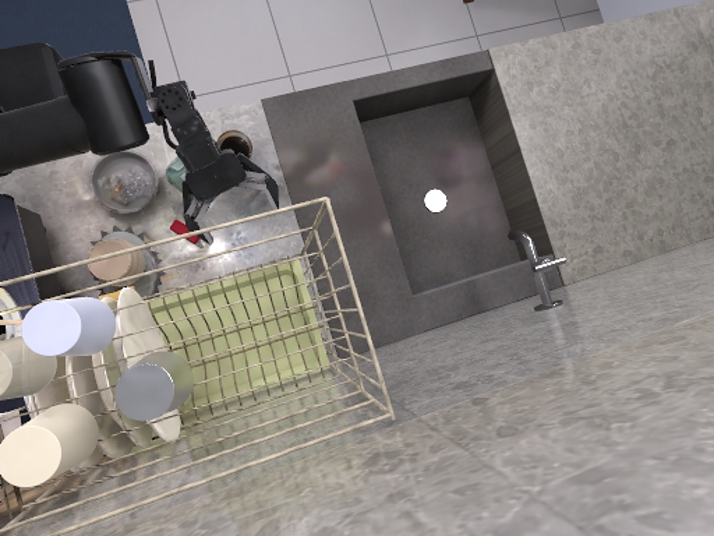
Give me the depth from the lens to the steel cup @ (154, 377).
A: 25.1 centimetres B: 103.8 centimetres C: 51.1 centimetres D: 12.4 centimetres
C
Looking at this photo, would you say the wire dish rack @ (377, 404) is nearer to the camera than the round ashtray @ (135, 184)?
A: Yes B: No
A
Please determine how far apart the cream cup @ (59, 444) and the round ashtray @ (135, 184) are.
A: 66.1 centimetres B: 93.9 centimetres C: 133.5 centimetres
A
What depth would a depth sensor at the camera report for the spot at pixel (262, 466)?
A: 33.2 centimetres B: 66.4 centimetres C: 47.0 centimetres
C
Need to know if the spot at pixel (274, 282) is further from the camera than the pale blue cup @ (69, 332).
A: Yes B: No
A
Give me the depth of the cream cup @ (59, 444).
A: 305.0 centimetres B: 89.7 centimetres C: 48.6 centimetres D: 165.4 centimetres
C
